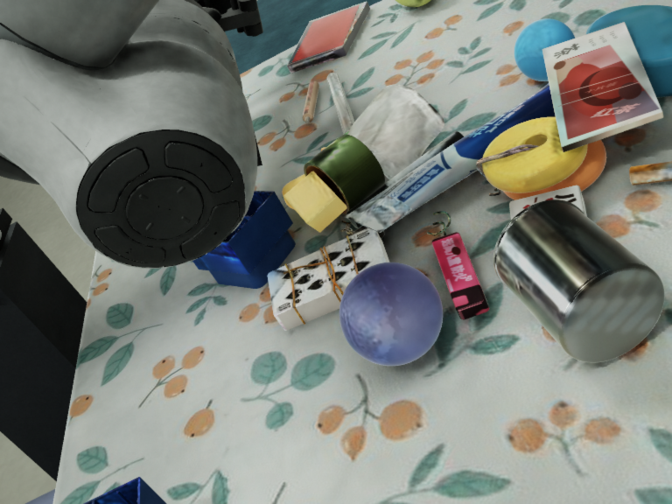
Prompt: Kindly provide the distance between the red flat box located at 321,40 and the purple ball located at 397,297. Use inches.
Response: About 23.1 in.

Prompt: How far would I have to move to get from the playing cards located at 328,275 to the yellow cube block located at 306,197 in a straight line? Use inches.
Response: Best guess: 3.4 in.

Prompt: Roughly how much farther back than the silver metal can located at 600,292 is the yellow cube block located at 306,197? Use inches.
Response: by 9.1 in

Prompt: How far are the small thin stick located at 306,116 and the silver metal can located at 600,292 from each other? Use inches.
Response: Looks like 19.1 in.

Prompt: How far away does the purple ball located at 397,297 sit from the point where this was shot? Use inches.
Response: The depth is 17.7 in.

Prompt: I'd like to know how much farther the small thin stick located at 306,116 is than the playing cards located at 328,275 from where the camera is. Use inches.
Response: 9.8 in behind.

